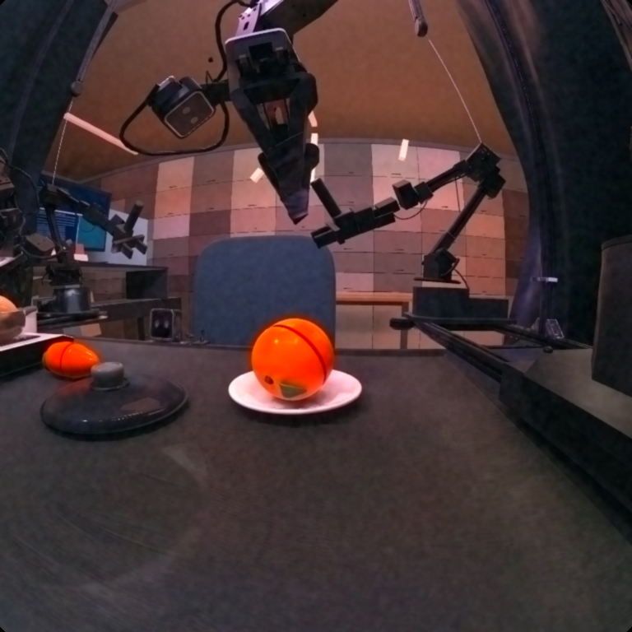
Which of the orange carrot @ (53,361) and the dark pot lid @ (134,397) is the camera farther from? orange carrot
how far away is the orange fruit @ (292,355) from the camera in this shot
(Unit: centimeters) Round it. 19
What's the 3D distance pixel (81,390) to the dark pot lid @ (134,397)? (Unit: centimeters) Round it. 5
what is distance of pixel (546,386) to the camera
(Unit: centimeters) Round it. 11
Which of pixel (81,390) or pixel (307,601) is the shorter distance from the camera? pixel (307,601)
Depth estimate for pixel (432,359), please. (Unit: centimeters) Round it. 35
